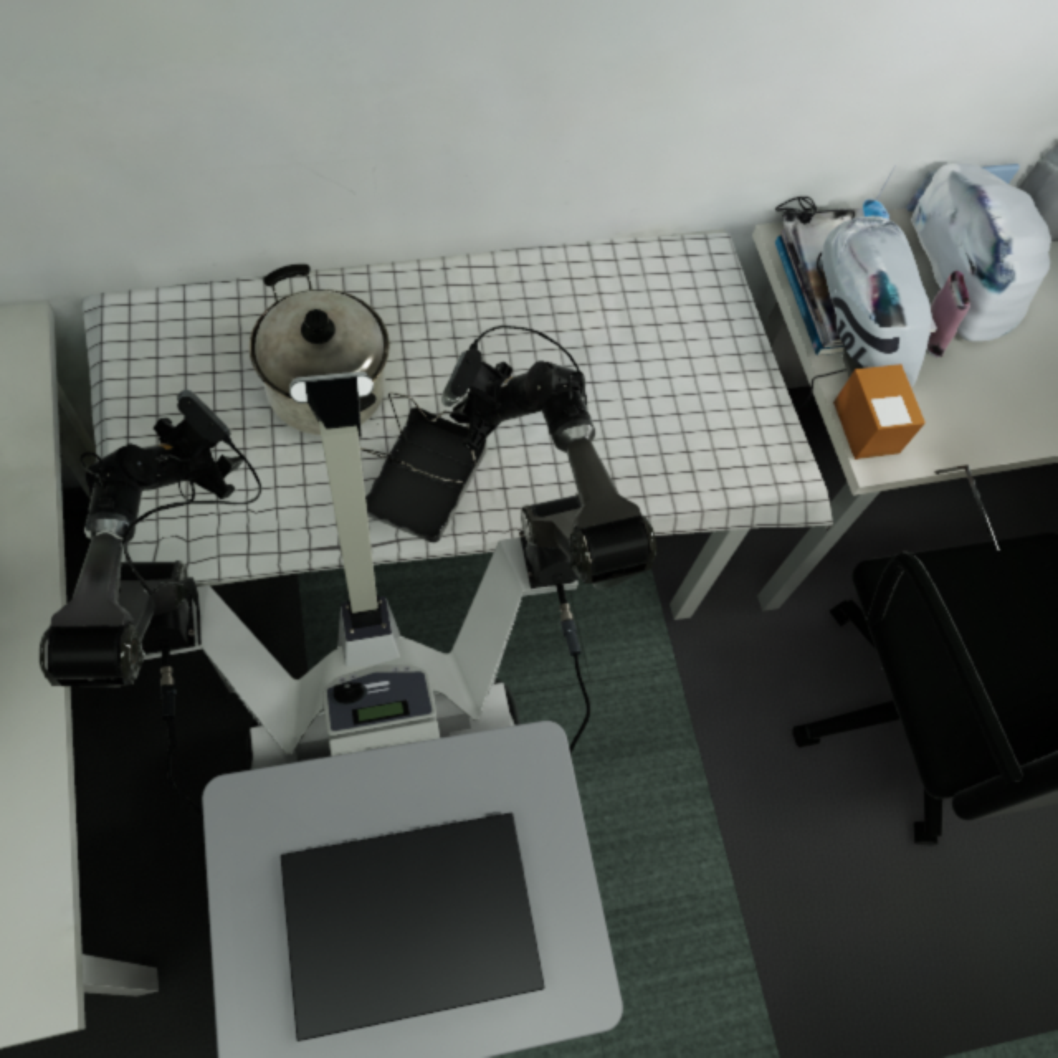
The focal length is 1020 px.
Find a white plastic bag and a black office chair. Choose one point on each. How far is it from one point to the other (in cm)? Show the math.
White plastic bag: at (986, 235), depth ≈ 184.5 cm
Black office chair: at (939, 630), depth ≈ 176.9 cm
Difference in the image plane ≈ 71.3 cm
Depth difference = 184.5 − 176.9 = 7.6 cm
Total distance = √(difference in the image plane² + depth difference²) = √(71.3² + 7.6²) = 71.7 cm
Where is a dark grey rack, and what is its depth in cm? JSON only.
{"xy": [415, 483], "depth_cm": 166.9}
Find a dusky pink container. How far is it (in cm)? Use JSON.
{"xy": [948, 316], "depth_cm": 187.0}
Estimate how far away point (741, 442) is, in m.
1.822
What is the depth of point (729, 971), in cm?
214.6
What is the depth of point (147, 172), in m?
1.611
